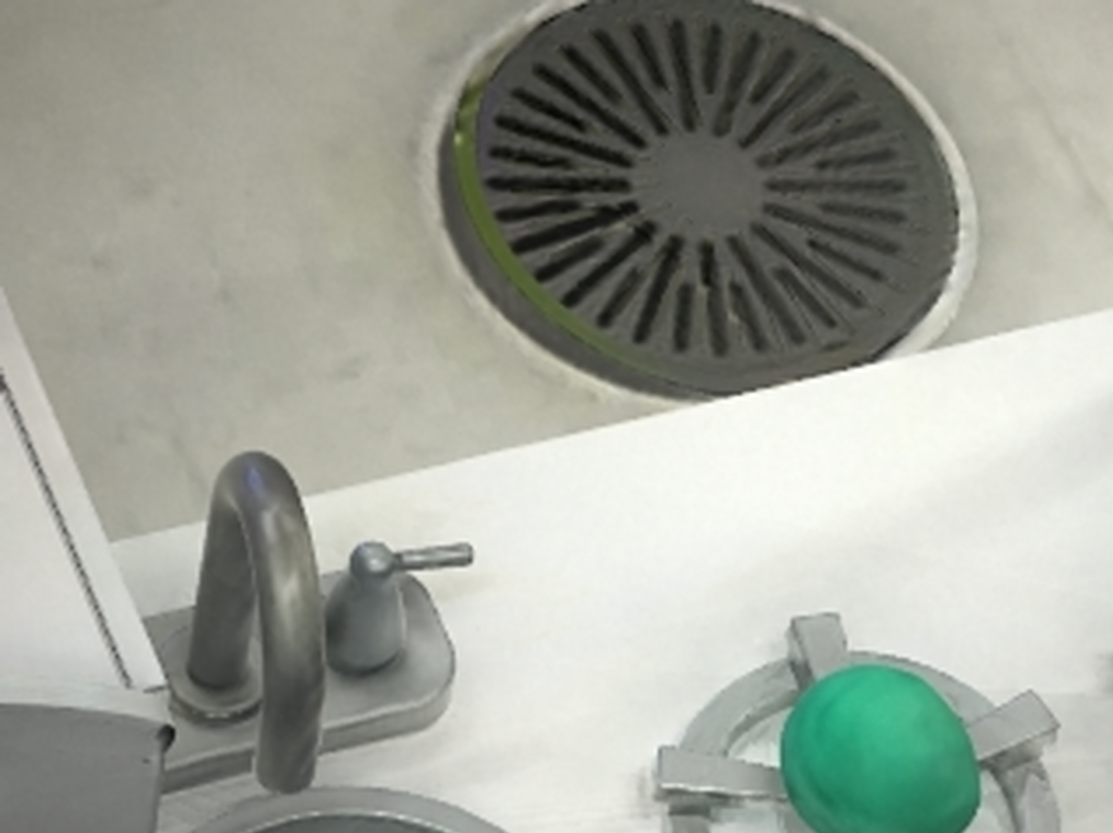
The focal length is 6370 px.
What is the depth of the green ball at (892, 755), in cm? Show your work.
Real span ≈ 6.1 cm
Opposite edges: (798, 819), (955, 714)
Apparent span = √((955 - 798)² + (819 - 714)²) = 189 px
Distance = focal length × real span / apparent span = 6370 × 6.1 / 189 = 205.6 cm
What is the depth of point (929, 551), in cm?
217.0
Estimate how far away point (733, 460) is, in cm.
217.4
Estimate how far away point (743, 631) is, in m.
2.136
